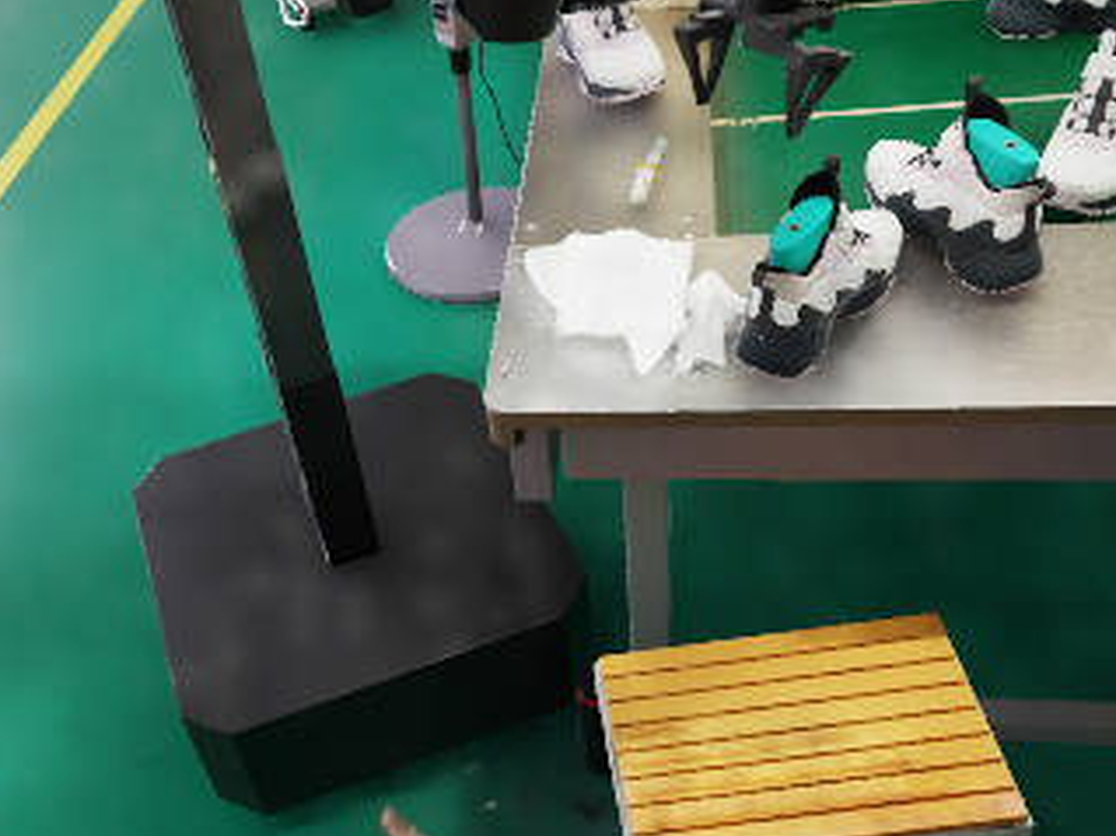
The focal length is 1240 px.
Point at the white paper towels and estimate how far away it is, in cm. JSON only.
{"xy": [624, 302], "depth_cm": 131.3}
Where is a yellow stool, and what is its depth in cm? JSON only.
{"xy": [771, 767], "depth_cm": 122.3}
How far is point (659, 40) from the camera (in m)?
1.797
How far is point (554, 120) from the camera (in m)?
1.667
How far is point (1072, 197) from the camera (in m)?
1.377
